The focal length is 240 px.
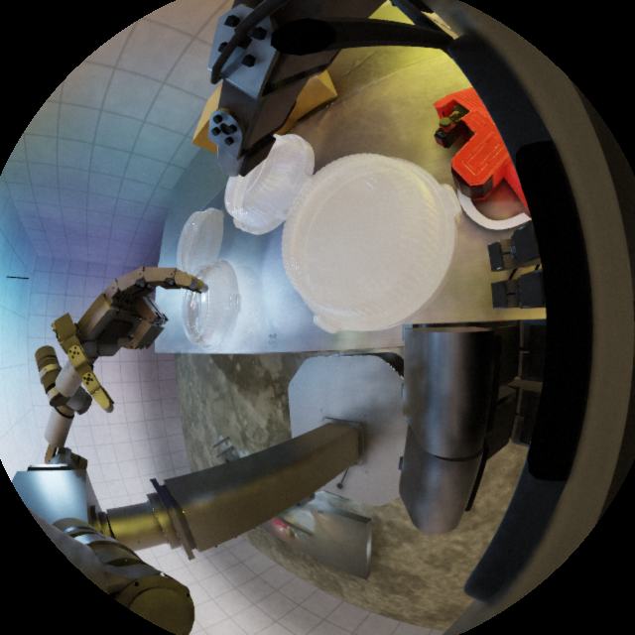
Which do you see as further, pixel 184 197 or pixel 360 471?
pixel 184 197

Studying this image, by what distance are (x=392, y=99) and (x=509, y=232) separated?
0.31m

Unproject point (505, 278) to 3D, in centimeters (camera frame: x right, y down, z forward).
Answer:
(20.4, -4.3, 20.2)

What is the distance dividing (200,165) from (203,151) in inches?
4.25

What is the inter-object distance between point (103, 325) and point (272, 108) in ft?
1.27

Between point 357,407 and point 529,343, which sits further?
point 357,407

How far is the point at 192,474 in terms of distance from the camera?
1.398 feet

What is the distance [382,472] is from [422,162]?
0.89m

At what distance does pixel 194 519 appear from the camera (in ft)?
0.99

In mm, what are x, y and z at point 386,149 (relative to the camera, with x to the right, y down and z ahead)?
(106, -259, 296)

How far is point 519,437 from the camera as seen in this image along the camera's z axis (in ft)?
0.22

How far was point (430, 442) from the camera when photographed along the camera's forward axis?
3.6 cm

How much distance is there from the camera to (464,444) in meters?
0.03

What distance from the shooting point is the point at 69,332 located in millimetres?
214

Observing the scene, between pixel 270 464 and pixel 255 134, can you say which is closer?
pixel 255 134

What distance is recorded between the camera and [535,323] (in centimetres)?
6.6

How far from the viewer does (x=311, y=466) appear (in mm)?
568

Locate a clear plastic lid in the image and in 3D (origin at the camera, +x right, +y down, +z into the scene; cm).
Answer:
(402, 219), at (7.9, -9.1, 20.2)
